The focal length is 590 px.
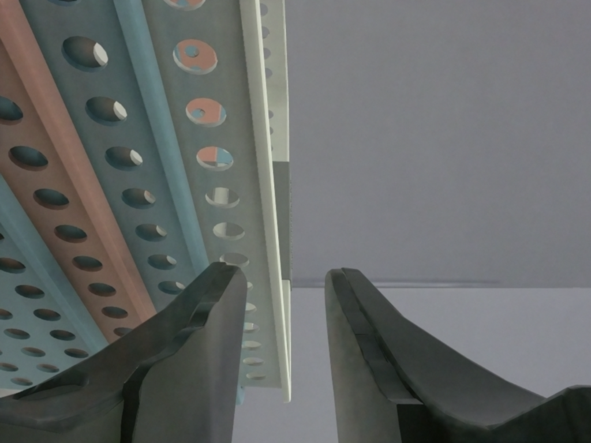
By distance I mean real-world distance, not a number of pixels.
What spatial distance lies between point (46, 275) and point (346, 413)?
9.5 centimetres

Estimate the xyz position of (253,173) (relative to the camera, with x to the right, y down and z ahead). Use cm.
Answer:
(-1.0, -1.2, 14.6)

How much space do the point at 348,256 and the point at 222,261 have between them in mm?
619

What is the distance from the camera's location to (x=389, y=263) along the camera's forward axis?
80.1 centimetres

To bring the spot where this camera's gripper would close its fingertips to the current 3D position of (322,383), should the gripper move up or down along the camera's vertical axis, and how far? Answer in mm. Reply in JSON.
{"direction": "down", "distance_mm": 192}

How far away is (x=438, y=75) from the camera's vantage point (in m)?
0.584

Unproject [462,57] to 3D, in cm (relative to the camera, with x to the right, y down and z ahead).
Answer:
(16.1, -15.9, 56.9)

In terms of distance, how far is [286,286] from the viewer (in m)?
0.298

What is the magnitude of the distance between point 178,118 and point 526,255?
0.737m

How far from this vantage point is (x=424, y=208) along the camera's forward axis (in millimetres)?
722

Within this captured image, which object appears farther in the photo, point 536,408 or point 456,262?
point 456,262

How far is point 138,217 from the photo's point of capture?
15.7 centimetres

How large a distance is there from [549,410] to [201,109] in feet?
1.148

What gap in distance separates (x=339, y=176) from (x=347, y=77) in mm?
133

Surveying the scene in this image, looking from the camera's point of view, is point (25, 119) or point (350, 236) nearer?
point (25, 119)

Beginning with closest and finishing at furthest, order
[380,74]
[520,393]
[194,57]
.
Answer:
1. [520,393]
2. [194,57]
3. [380,74]

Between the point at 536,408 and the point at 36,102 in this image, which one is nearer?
the point at 536,408

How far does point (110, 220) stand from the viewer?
15.1 cm

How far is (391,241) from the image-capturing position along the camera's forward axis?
76.7 centimetres

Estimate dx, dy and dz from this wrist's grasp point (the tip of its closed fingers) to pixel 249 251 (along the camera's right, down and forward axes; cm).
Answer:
(-1.1, -0.2, 2.8)

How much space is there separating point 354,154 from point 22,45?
1.861ft

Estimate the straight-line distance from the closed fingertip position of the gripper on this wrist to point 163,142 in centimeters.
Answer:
4.2

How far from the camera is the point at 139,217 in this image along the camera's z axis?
157mm

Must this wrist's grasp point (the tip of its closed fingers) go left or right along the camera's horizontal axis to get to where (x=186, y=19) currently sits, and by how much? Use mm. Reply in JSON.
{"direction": "left", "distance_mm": 18}

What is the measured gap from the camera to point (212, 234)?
167 mm

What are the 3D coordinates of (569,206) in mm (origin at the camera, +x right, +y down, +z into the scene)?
(334, -18, 718)

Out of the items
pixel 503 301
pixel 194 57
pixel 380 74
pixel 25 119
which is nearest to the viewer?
pixel 25 119
